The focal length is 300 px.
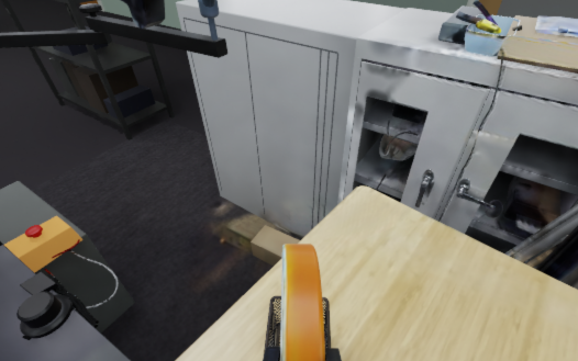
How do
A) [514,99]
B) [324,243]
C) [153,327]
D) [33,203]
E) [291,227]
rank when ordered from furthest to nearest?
1. [291,227]
2. [153,327]
3. [33,203]
4. [514,99]
5. [324,243]

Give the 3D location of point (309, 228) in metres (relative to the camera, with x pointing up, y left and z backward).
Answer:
(-0.243, -0.105, -1.538)

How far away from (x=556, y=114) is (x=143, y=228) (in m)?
1.82

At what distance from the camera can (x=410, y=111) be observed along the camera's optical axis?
100.1 centimetres

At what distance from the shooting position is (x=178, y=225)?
68.50 inches

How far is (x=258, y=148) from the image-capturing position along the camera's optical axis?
1.41 meters

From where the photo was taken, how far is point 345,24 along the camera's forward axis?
96.0cm

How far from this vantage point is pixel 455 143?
2.779ft

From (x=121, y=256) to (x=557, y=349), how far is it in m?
1.72

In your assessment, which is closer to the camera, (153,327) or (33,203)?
(33,203)

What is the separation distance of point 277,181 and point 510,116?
971mm

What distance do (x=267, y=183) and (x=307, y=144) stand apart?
39.9 centimetres

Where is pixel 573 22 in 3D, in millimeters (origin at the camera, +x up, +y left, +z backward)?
(393, -705, -712)

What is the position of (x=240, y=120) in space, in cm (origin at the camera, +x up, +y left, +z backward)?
(27.2, 21.8, -137.5)

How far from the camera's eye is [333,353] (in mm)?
144

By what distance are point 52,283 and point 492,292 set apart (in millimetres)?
797

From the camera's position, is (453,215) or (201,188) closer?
(453,215)

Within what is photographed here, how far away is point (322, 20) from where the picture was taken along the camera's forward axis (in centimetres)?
100.0

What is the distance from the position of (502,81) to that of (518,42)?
0.288 feet

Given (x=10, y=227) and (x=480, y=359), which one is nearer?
(x=480, y=359)

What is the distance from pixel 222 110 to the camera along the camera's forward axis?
1409 millimetres

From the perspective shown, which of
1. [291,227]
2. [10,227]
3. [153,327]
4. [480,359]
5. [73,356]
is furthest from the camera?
[291,227]

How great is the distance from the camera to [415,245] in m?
0.45
